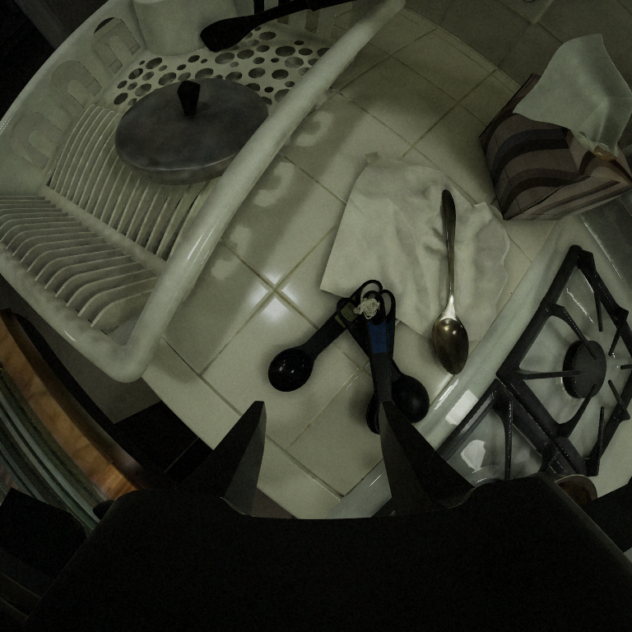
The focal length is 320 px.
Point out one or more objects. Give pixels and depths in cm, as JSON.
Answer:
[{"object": "white dish rack", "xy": [82, 258], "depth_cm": 23.3}, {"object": "white cloth", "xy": [401, 211], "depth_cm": 30.2}, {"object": "measuring spoons", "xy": [379, 349], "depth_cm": 27.6}, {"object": "burner grate", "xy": [541, 442], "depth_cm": 30.3}, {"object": "metal spoon", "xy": [443, 335], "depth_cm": 30.0}, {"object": "silver pot lid", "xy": [213, 114], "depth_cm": 25.0}]

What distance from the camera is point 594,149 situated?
186mm

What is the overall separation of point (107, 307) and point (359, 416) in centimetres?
24.0

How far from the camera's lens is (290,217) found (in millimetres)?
306

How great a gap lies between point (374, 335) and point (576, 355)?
291 millimetres

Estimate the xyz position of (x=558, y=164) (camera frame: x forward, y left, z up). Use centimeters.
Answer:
(20.6, -21.4, 13.4)

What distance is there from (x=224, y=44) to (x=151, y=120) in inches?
6.31

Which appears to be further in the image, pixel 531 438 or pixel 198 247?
pixel 531 438

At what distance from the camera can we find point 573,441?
0.340 metres

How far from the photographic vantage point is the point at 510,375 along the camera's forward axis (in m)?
0.302

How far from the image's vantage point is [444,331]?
0.300 m

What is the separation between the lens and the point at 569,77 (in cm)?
12.8

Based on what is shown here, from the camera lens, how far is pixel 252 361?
29.8 centimetres

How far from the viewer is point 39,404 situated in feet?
1.057

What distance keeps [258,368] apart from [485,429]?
27.7 cm

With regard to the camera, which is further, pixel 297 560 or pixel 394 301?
pixel 394 301

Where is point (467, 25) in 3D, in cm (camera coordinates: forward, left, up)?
(29.5, -22.0, 42.4)

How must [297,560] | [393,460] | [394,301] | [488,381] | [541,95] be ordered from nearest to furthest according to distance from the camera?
[297,560] < [393,460] < [541,95] < [394,301] < [488,381]
